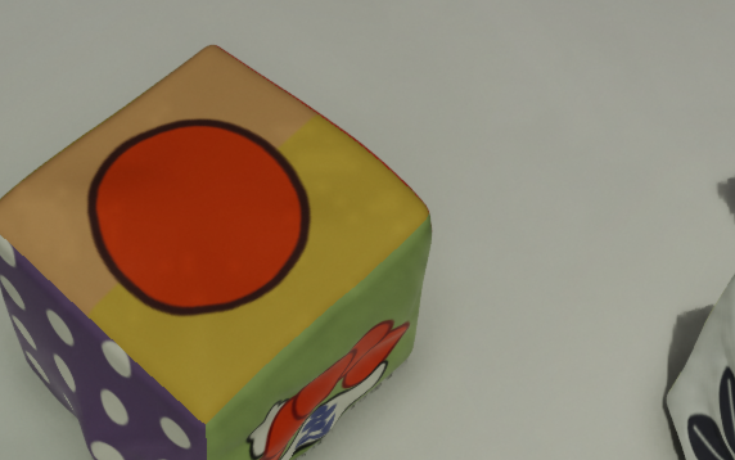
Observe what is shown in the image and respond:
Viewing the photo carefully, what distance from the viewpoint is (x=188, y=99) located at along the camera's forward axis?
46.0 centimetres

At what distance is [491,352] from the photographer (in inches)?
20.20

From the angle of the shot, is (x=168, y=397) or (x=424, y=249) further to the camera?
(x=424, y=249)

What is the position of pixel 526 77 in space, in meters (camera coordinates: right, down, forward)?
(0.046, -0.044, 0.556)

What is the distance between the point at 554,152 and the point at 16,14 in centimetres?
15.9

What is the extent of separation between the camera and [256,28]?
22.00 inches

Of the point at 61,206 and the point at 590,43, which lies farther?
the point at 590,43

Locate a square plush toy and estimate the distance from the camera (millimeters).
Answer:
(156, 327), 424 millimeters

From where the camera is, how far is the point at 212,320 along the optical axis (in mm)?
424

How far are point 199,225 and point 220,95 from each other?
3.9 cm

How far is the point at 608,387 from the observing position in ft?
1.67

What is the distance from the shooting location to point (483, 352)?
51.3cm

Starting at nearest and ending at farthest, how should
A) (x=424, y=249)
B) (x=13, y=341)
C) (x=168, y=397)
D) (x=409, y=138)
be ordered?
(x=168, y=397) → (x=424, y=249) → (x=13, y=341) → (x=409, y=138)

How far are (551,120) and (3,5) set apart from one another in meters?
0.16

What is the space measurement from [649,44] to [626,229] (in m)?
0.06

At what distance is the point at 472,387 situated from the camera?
0.51 m

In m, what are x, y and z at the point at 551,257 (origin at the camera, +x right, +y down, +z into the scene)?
(0.050, 0.008, 0.528)

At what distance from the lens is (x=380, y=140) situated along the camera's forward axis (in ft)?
1.78
